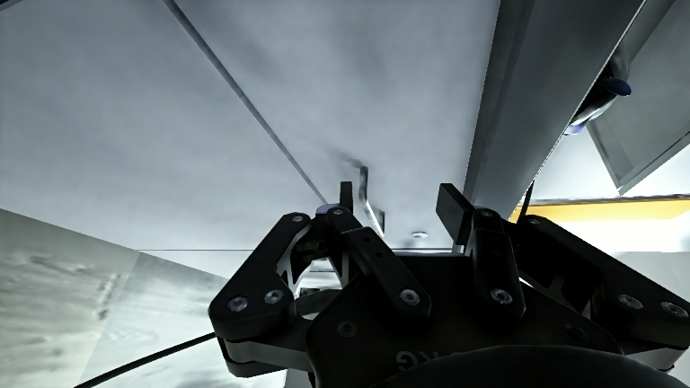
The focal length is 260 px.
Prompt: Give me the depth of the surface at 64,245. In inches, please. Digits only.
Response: 22.5

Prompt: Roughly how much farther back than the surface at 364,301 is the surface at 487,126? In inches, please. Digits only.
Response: 5.0

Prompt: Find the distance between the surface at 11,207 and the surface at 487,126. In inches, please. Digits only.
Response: 27.5

